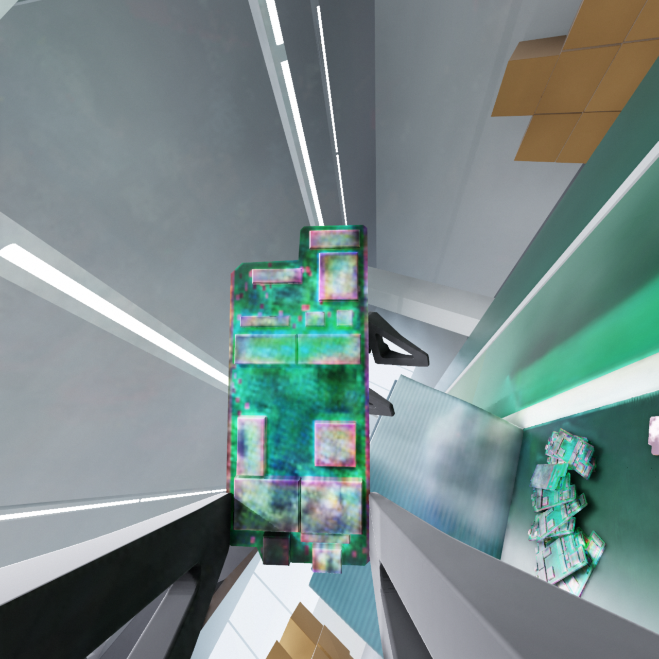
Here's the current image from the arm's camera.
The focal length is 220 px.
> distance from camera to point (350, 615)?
369mm
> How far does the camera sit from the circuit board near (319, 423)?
60mm
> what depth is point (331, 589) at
388mm
